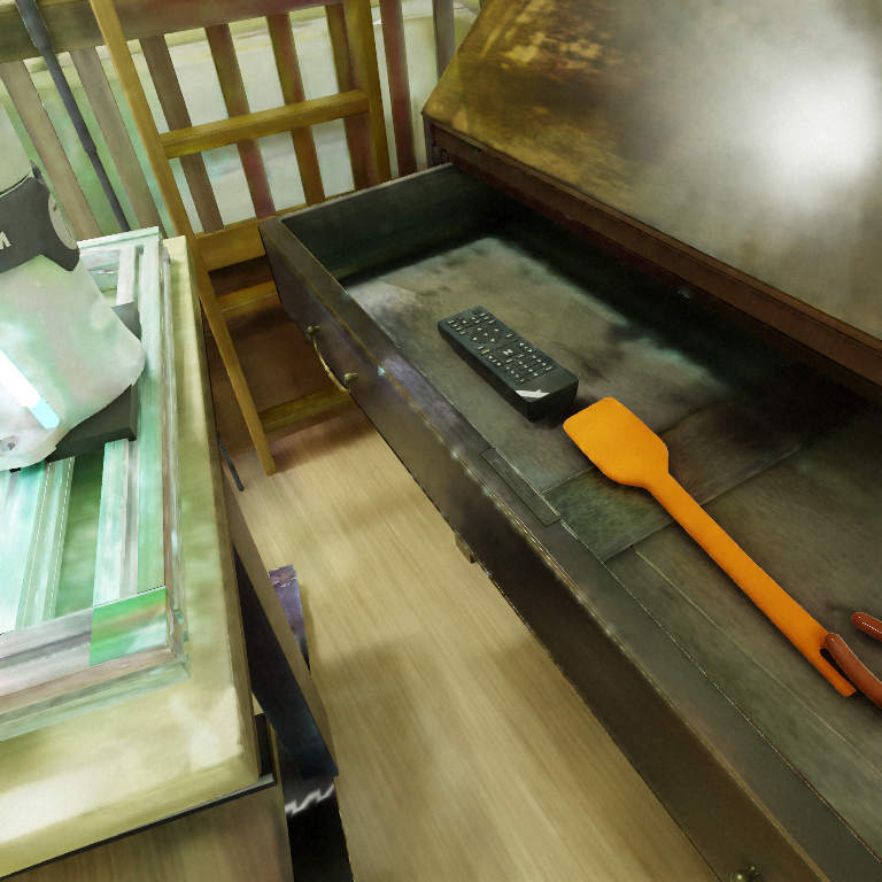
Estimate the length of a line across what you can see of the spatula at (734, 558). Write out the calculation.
True size ≈ 22.7 cm
Opposite edges: (584, 408), (823, 647)
Size in the image = √((823 − 584)² + (647 − 408)²) = 338 px
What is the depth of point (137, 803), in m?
0.306
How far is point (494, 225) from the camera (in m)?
0.813
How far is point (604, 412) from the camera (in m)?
0.516
